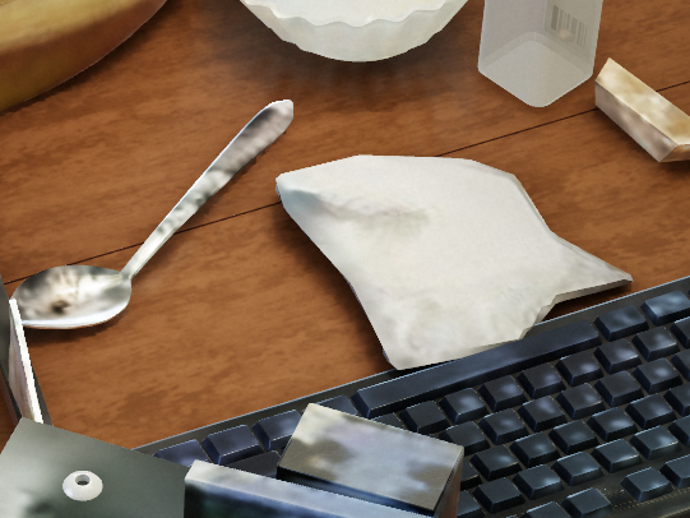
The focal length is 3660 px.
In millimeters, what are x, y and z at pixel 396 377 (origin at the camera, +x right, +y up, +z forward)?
(22, -51, 1595)

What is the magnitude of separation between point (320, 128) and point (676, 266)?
184 mm

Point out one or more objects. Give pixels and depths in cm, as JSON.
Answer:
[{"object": "jar", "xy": [524, 59], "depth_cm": 172.7}, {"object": "metal spoon", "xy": [65, 308], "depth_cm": 162.5}]

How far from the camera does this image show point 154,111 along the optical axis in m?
1.728

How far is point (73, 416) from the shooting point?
5.190ft

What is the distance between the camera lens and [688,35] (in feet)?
5.876

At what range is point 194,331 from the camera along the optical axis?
162.4 centimetres

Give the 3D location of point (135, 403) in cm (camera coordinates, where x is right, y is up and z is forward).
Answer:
(-9.1, -6.3, 159.0)

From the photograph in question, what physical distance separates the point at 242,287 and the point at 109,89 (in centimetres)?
14.7

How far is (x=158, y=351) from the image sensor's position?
5.294ft

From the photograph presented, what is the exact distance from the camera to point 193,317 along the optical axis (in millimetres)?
1630

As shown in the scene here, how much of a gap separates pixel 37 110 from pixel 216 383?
196 mm

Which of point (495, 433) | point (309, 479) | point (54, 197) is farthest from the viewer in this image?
point (54, 197)

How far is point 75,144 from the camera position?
170.8 cm

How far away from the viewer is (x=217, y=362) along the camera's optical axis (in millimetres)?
1610

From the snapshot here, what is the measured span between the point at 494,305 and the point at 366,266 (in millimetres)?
61

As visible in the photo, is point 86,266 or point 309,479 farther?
point 86,266

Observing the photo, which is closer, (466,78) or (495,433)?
(495,433)
